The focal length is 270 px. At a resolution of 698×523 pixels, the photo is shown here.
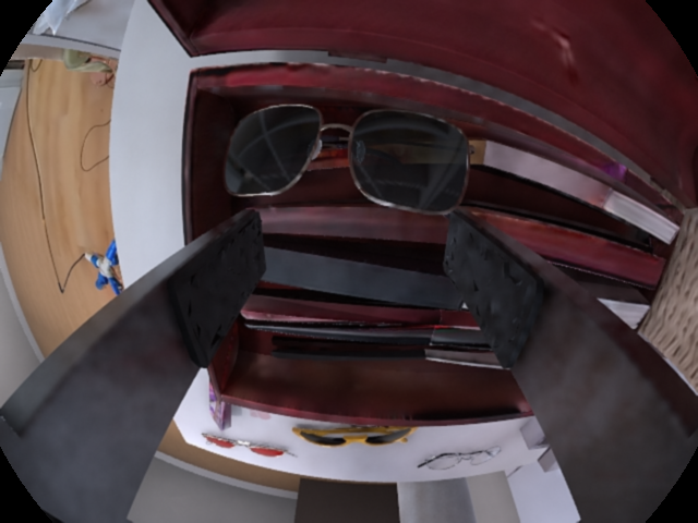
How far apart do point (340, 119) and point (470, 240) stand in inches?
4.29

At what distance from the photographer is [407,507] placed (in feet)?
1.25

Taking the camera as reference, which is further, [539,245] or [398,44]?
[539,245]

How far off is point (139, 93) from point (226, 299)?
208 mm

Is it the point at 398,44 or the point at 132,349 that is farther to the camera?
the point at 398,44

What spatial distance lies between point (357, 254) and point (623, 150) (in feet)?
0.58

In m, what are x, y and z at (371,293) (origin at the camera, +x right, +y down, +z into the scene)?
(0.013, 0.019, 0.160)

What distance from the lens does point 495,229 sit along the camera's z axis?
0.07 m

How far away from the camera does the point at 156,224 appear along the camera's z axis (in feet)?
0.60

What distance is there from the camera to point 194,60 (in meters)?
0.13

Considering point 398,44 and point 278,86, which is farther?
point 278,86

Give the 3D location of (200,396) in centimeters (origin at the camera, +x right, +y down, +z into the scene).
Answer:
(-17.9, 16.2, 26.5)

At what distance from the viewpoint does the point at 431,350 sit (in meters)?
0.20

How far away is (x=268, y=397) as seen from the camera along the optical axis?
7.07 inches

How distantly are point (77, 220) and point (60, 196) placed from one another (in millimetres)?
222

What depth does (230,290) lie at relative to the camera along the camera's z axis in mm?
66

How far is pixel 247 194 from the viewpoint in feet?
0.42

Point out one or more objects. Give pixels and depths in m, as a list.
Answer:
- square dark sunglasses (389, 161): 0.114 m
- yellow half rim sunglasses (360, 438): 0.254 m
- slim slab (542, 166): 0.125 m
